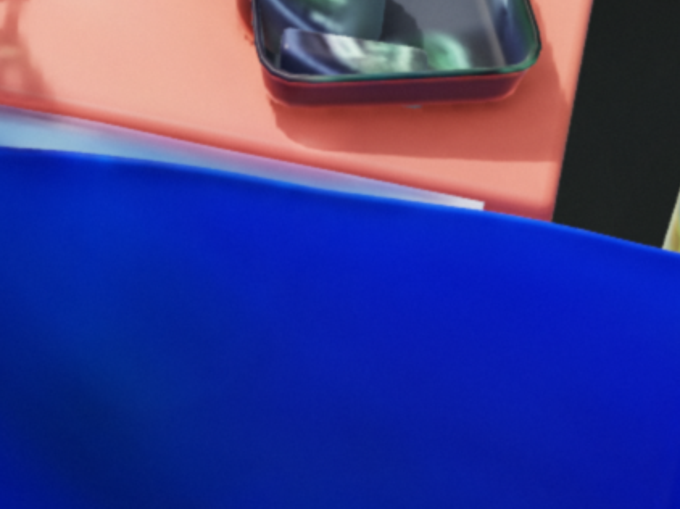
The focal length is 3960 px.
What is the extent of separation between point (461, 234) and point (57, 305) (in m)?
0.260

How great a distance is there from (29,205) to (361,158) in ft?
0.670

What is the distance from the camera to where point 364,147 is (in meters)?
2.424

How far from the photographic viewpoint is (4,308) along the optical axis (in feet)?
8.071

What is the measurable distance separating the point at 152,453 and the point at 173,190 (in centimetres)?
22.3

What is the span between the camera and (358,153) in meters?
2.419

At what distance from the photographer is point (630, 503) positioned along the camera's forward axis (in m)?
2.534

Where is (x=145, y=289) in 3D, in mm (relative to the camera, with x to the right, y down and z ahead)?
(-120, 21, 2448)

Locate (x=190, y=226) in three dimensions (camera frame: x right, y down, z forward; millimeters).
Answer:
(-91, -17, 2413)

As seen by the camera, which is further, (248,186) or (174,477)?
(174,477)

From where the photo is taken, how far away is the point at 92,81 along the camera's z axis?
2438 millimetres

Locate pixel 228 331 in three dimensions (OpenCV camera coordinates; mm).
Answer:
(-70, 48, 2468)

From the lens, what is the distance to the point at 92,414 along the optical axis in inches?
99.24

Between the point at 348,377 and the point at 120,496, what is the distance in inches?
7.31

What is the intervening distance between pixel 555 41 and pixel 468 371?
0.222m

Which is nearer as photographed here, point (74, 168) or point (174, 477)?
point (74, 168)

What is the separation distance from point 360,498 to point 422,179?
0.855 ft

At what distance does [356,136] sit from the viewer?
7.977 feet

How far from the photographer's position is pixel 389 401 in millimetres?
2504

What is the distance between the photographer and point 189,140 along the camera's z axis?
7.937 feet
